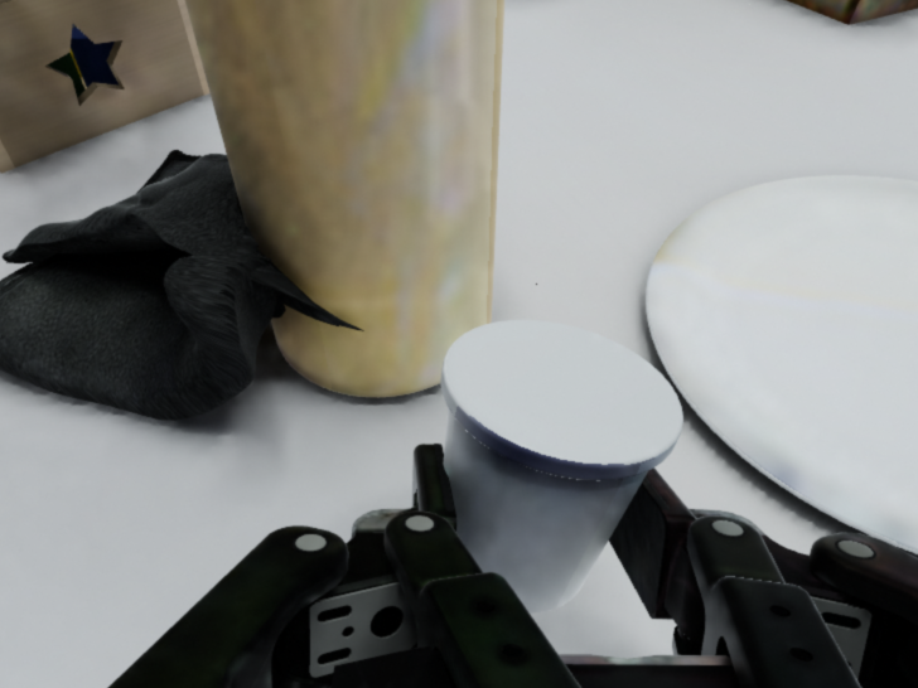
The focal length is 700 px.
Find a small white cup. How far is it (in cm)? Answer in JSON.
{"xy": [530, 461], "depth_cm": 12.0}
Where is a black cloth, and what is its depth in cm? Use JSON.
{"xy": [159, 324], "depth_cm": 26.2}
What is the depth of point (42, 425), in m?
0.270
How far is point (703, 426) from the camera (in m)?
0.249
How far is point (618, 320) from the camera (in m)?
0.288
